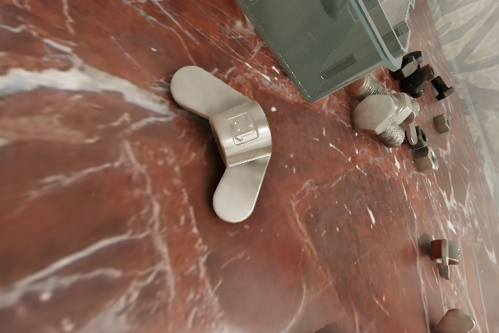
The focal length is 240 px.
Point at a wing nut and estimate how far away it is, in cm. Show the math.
Location: (244, 176)
Edges: (206, 71), (255, 205)
Apparent size = √((255 - 206)² + (205 - 71)²) = 143 px
True size ≈ 4.8 cm
Distance from the camera = focal length · true size / apparent size = 240 · 4.8 / 143 = 8.1 cm
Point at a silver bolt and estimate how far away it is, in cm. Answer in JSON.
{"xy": [377, 110], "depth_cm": 15.8}
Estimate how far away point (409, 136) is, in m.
0.220
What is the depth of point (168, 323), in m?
0.068
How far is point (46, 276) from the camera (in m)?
0.054
